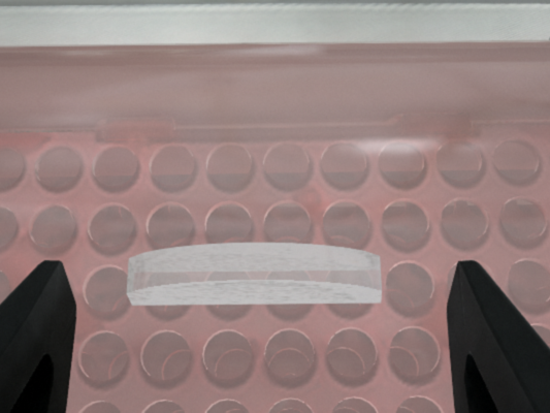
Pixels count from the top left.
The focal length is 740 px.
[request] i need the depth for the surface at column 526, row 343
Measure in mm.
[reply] Along the camera's viewing axis, the surface at column 526, row 343 is 99mm out.
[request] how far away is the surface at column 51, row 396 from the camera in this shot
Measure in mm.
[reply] The surface at column 51, row 396 has a depth from the camera of 118mm.
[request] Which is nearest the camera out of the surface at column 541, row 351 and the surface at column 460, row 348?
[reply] Of the surface at column 541, row 351 and the surface at column 460, row 348, nearest the camera position is the surface at column 541, row 351.
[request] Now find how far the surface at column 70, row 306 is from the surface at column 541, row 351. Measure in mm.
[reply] The surface at column 541, row 351 and the surface at column 70, row 306 are 76mm apart.
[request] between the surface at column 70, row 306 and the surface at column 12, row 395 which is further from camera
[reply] Comparing how far the surface at column 70, row 306 and the surface at column 12, row 395 are from the camera, the farther is the surface at column 70, row 306.
